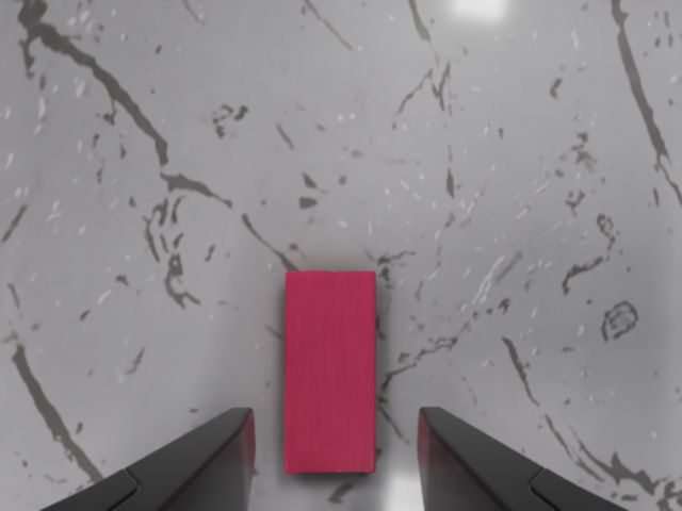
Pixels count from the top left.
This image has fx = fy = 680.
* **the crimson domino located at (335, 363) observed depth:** 14.6 centimetres
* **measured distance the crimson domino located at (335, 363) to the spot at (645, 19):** 10.9 centimetres
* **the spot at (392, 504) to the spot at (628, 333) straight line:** 6.7 centimetres
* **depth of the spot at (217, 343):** 15.1 centimetres
